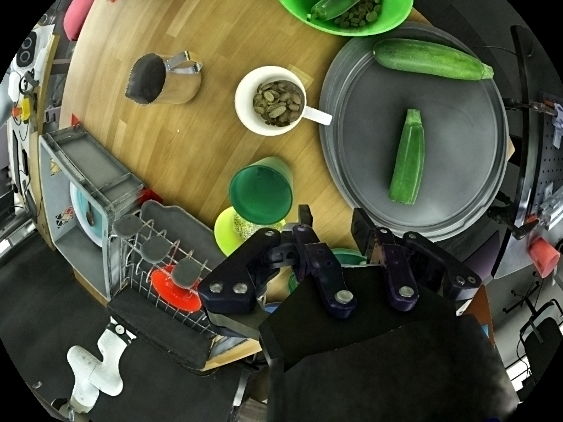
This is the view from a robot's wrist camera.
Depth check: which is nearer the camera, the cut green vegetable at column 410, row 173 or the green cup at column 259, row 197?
the cut green vegetable

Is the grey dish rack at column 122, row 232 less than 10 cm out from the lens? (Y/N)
N

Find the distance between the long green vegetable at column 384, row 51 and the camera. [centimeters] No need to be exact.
18 cm

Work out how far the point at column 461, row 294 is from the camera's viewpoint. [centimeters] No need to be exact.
7 cm

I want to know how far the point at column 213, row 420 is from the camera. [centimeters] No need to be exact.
72 cm

